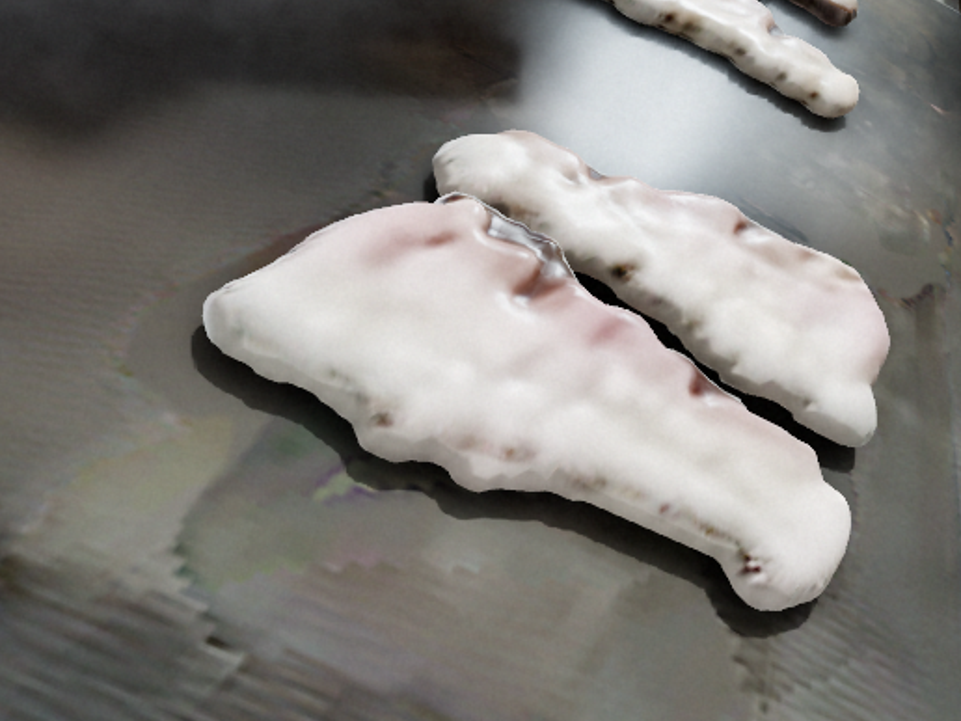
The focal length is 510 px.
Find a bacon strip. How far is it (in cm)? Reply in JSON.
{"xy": [790, 297], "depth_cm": 13.2}
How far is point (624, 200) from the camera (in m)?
0.132
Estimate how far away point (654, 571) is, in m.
0.101
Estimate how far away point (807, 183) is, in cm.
17.1
